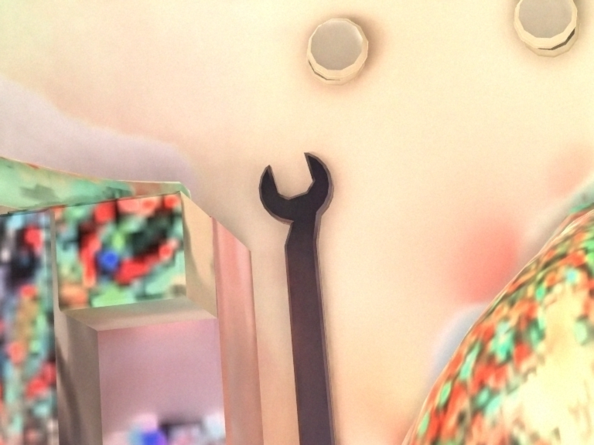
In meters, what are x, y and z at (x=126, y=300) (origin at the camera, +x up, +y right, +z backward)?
(-0.018, -0.039, -0.425)

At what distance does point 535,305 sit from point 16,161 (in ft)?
0.415

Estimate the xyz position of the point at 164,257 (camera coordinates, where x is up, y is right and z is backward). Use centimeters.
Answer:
(-0.8, -3.1, -42.5)

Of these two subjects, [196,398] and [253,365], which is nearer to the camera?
[196,398]

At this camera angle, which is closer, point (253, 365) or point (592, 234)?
point (592, 234)

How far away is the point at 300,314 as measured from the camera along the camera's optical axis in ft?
1.603

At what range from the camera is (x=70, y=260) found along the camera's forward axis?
0.429 meters

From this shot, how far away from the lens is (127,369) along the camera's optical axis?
0.452 m

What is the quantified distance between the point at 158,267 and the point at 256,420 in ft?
0.240

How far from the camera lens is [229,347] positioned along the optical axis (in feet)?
1.508

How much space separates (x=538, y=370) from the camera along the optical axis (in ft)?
1.357

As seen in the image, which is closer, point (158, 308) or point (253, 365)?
point (158, 308)

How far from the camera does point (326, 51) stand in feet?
1.619

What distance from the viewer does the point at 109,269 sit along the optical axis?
1.401ft

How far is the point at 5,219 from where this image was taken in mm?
430

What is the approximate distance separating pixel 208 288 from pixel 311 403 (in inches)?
2.17

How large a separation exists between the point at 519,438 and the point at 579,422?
1.6 cm
